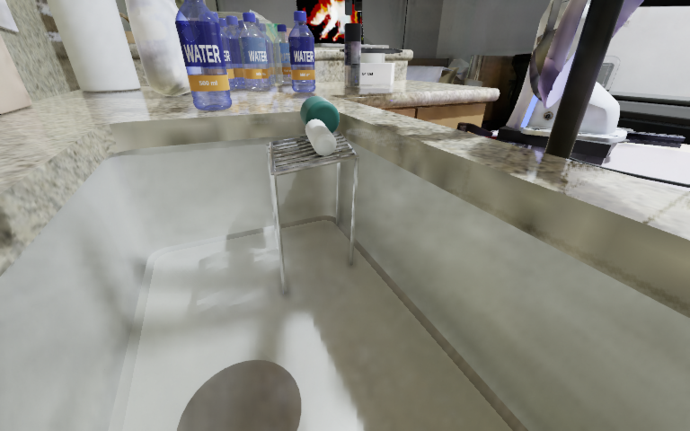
In camera coordinates, the blue capped water bottle @ (202,25) has a depth of 431 millimetres.
The camera sees the white paper roll @ (95,40) at a depth of 716 millimetres.
In camera coordinates, the point at (9,294) has a depth of 183 millimetres.
The straight-line distance between the point at (207,204) and the blue capped water bottle @ (202,25) is 271 millimetres.
